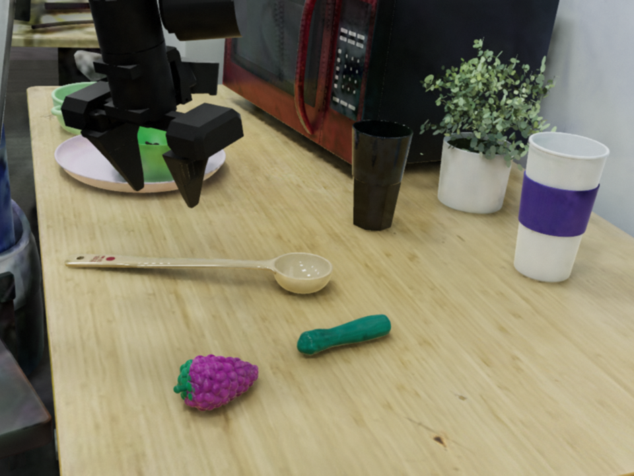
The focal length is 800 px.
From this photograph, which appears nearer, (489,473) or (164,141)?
(489,473)

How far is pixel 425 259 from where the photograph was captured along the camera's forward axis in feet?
3.202

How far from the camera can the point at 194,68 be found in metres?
0.744

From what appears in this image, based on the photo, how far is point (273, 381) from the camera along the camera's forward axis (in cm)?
72.2

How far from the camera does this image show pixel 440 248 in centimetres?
100.9

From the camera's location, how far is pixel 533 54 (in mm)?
1263

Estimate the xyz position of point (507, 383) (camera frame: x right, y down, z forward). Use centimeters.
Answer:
(17.8, 13.6, 74.7)

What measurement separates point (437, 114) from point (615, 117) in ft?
0.857

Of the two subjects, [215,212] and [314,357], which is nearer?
[314,357]

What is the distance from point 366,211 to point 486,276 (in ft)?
0.581

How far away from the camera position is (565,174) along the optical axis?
87.7 cm

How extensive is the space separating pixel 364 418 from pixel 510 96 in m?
0.560

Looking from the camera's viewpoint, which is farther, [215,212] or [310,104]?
[310,104]

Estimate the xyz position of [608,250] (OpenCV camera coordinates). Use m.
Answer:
(0.380, 0.016, 1.044)

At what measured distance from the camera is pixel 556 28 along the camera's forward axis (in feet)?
4.269

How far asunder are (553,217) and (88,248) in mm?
534

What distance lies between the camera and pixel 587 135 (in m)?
1.243
